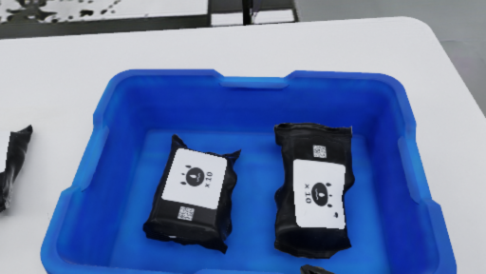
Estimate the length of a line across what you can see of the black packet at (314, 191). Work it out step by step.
Physical span ≈ 13.4 cm
Edge pixels: (313, 122), (315, 258)
Span in the image = sqrt((315 - 313)^2 + (258 - 122)^2) = 136 px
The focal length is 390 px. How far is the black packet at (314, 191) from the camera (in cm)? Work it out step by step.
Depth = focal length * physical span / span in the image = 390 * 13.4 / 136 = 38.4 cm
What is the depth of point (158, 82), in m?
0.437
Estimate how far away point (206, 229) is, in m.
0.352
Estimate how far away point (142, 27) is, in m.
1.930
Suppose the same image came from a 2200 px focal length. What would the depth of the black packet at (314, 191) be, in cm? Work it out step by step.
Depth = focal length * physical span / span in the image = 2200 * 13.4 / 136 = 216.8 cm
